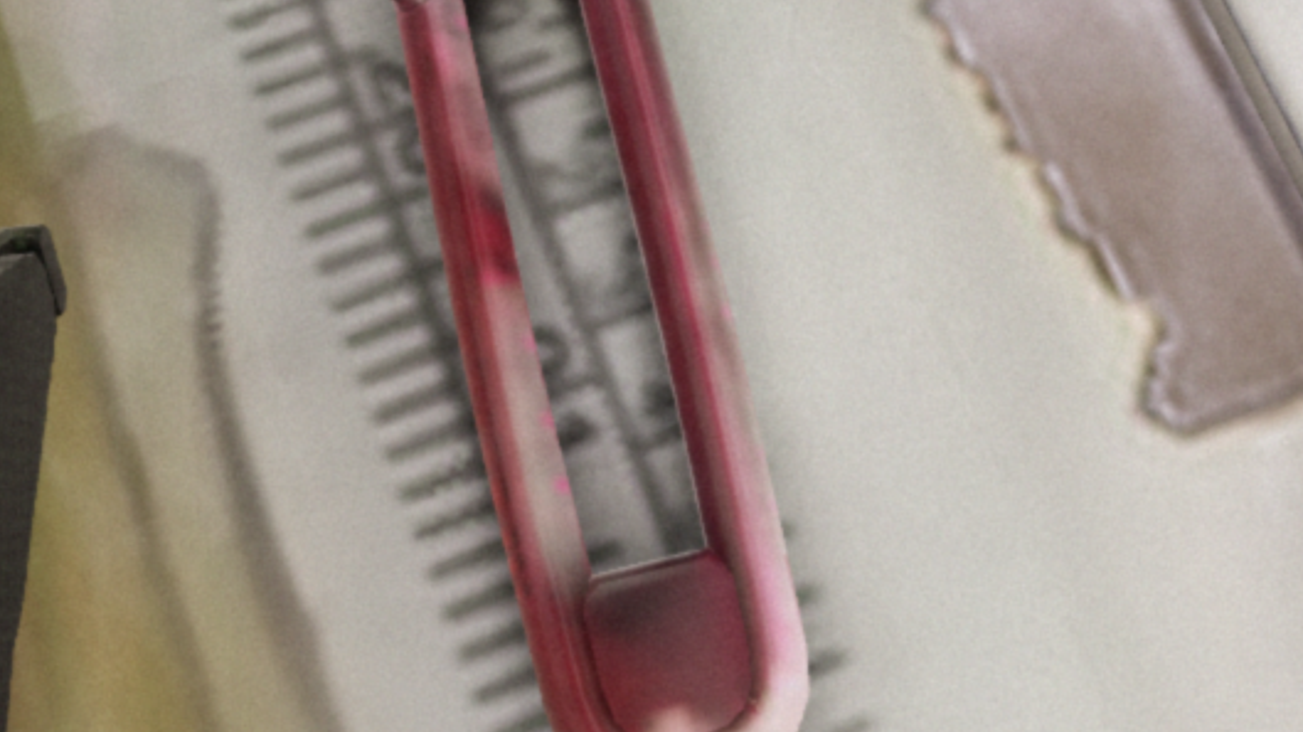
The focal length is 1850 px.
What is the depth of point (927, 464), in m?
0.141
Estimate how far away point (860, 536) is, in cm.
13.9
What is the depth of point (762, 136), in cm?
14.9
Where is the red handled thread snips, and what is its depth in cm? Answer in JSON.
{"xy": [732, 683], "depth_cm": 12.7}
